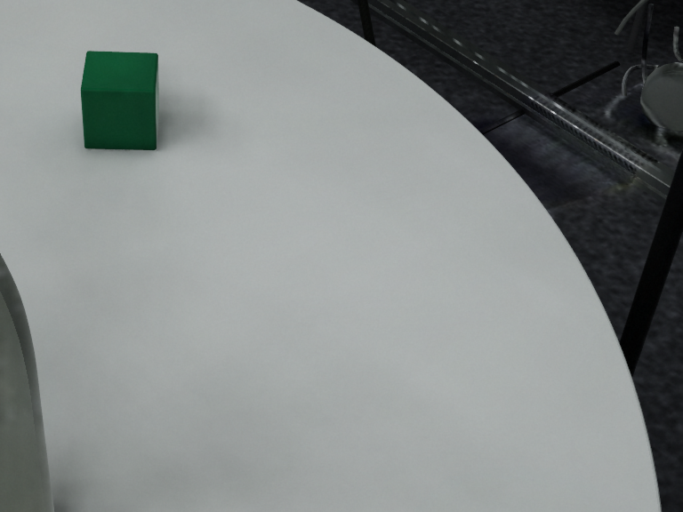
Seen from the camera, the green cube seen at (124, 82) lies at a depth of 32.7 inches.
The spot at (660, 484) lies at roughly 63.8 inches from the camera.
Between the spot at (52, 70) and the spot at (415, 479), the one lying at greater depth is the spot at (52, 70).
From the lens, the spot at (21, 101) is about 35.0 inches away.
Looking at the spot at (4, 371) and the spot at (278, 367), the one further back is the spot at (278, 367).
